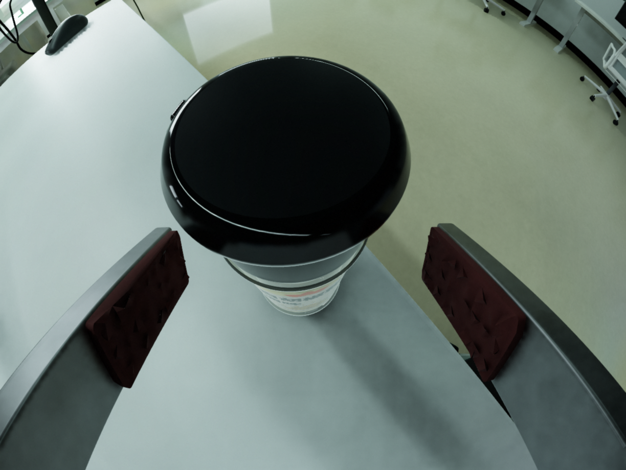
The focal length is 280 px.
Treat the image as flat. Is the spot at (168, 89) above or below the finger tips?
Above.
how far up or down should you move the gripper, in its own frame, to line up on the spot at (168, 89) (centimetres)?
Up by 7.0 centimetres.
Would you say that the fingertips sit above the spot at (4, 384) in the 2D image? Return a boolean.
True.
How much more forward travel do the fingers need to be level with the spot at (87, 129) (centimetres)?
14.6 centimetres.
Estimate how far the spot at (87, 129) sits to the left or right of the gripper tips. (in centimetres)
Left by 19.7 centimetres.
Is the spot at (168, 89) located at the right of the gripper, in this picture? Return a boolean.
False
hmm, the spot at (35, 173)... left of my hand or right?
Left.
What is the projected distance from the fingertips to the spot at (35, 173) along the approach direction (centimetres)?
11.8 centimetres.
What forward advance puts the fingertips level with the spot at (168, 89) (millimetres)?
166 millimetres.
